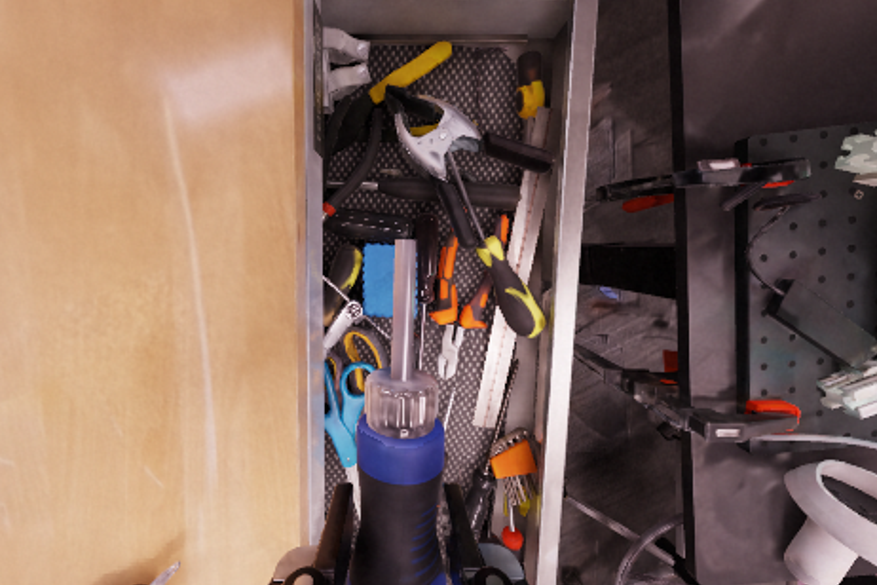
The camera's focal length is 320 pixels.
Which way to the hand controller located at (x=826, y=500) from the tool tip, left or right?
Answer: Right, judging by the image.
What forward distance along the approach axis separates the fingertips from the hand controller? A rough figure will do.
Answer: Roughly 13 cm.
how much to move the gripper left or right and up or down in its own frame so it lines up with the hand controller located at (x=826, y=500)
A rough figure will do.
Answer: The gripper should go 36 cm to the right and 11 cm down.
